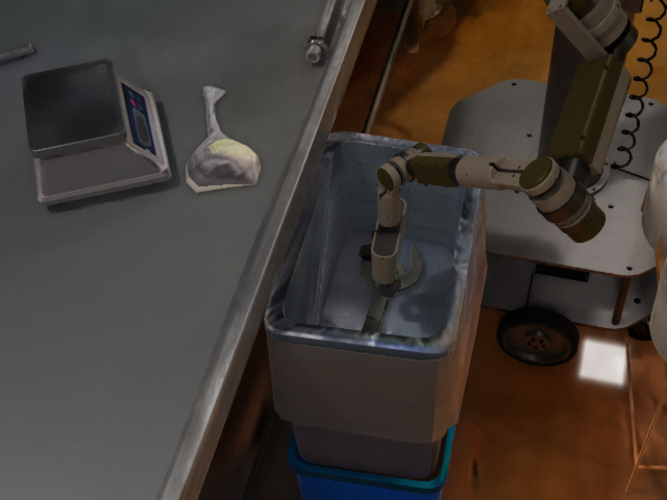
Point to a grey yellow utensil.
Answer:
(226, 166)

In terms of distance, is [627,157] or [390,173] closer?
[390,173]

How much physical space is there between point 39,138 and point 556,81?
3.629 ft

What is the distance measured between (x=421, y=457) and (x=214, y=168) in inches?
28.79

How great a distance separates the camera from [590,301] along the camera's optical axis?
2.74 m

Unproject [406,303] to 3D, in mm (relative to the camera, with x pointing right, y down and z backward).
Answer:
(153, 112, -2367)

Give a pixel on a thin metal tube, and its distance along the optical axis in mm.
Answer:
[28,48], 2347 mm

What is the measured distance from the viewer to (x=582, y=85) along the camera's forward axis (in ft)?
6.08

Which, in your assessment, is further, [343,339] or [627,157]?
[627,157]

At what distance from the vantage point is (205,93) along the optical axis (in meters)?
2.26

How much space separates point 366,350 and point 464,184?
1.152 feet

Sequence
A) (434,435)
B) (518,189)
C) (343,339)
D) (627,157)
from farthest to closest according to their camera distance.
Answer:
(627,157), (434,435), (343,339), (518,189)

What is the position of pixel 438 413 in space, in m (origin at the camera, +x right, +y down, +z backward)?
(0.196, 0.306, -2.134)

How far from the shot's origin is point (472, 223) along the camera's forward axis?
214.9 cm

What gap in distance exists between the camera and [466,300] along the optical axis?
2.08 meters

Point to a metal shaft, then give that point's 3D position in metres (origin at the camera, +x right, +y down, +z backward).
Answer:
(318, 42), at (-0.030, -0.416, -2.280)

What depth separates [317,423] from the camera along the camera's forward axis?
2.22 metres

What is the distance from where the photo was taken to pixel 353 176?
2.37m

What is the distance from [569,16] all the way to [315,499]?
1.25 m

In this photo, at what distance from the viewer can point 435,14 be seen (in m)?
3.59

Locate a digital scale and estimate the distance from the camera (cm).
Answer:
(85, 143), 199.9 cm
